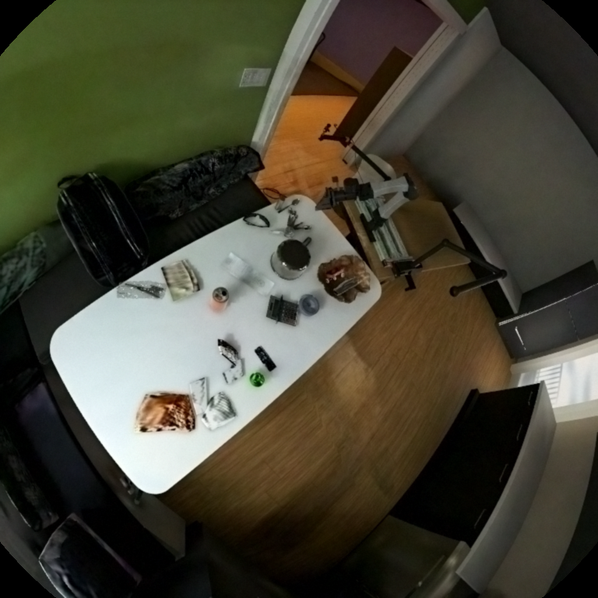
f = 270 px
Taking 300 cm as the threshold, is the steel pot at pixel (290,269) beyond it from the camera?

Nope

Taking 50 cm as the threshold, is the black backpack at pixel (117,240) beyond it from the camera?

Yep

Taking 35 cm as the threshold, is the snack bag at pixel (171,411) beyond it from the camera?

Yep

Taking 100 cm as the threshold, is the patterned bolster cushion at pixel (160,188) beyond it from the camera?

Yep

Taking 40 cm as the threshold, is the flat striped rectangle at pixel (178,273) beyond it from the camera?

Yep

